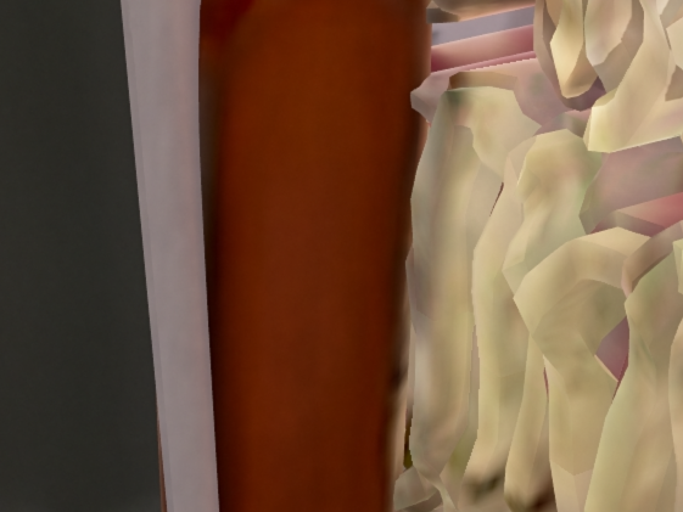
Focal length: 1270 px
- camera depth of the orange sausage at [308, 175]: 14.0 cm
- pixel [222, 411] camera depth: 15.2 cm
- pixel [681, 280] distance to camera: 10.6 cm
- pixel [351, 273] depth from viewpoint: 14.8 cm
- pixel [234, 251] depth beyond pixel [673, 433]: 3.4 cm
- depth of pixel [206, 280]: 14.6 cm
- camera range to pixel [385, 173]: 14.6 cm
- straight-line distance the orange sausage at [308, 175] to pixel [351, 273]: 1.4 cm
